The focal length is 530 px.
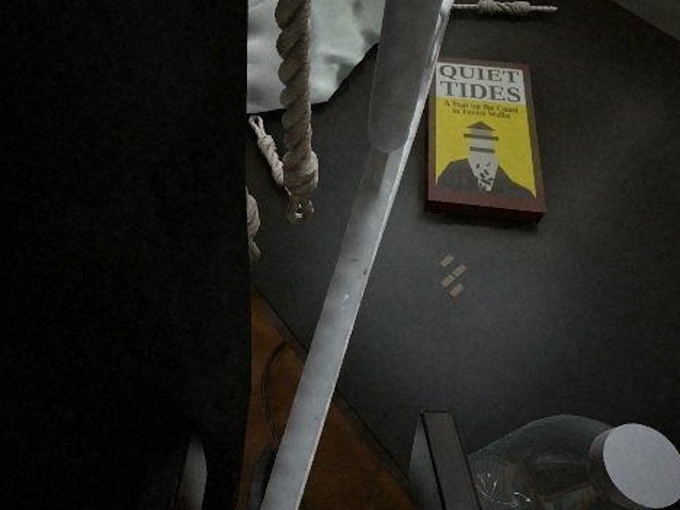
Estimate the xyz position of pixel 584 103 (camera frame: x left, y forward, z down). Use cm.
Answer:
(-25.7, 57.5, -16.0)

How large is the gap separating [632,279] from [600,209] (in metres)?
0.073

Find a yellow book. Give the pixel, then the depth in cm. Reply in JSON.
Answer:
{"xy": [493, 115], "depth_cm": 53.4}

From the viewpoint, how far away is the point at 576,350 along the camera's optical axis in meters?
0.441

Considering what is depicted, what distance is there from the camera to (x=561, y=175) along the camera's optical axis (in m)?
0.528

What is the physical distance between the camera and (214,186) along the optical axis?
0.058 metres

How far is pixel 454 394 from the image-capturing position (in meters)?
0.417

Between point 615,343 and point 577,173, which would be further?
point 577,173

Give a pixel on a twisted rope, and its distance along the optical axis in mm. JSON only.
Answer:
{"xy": [298, 86], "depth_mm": 176}

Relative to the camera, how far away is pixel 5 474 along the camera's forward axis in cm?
8.0

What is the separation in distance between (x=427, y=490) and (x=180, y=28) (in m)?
0.090

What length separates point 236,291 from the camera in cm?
8.2

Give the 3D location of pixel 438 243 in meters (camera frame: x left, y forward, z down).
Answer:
(-0.087, 0.482, -0.010)

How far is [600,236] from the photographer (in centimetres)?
49.6

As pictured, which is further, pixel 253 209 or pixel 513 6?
pixel 513 6

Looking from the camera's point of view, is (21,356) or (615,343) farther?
(615,343)

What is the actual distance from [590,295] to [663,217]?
11.8 centimetres

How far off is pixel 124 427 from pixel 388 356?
32.7cm

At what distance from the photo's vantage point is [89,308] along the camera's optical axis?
0.064 m
